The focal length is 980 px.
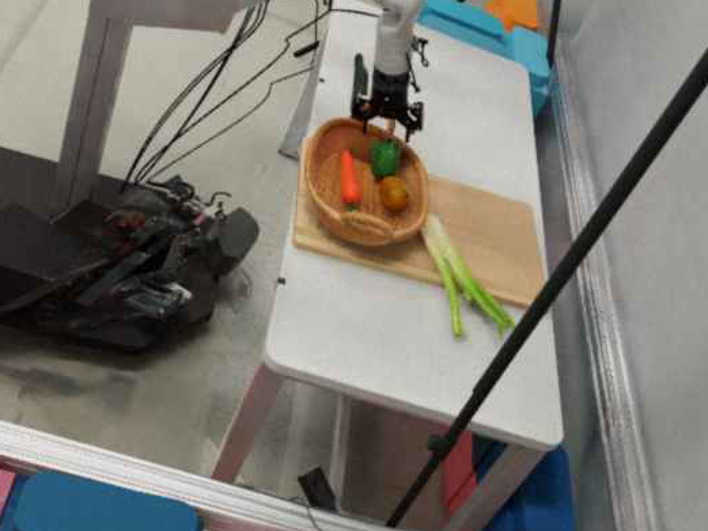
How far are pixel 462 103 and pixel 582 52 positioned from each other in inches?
24.97

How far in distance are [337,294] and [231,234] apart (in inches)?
23.72

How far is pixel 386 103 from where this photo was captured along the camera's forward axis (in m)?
1.989

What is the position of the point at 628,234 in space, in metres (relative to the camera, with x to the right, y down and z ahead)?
(0.666, -0.076, 2.355)

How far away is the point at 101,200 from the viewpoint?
2.534m

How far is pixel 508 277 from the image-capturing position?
83.18 inches

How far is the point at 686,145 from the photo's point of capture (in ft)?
7.224

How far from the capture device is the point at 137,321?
2.299m

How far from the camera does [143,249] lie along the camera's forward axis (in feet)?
7.821

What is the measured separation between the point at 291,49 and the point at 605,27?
1.176 meters

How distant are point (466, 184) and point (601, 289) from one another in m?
0.407

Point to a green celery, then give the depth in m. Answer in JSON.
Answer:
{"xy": [450, 270], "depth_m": 2.037}

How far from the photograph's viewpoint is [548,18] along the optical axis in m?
3.218

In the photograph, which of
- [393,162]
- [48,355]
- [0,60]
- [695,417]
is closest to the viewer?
[695,417]

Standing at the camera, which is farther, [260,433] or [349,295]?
[260,433]

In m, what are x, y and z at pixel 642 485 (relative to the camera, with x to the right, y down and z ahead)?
(0.574, 0.438, 1.926)

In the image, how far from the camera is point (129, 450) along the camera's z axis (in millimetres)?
2174

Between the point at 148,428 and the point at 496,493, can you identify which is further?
the point at 148,428
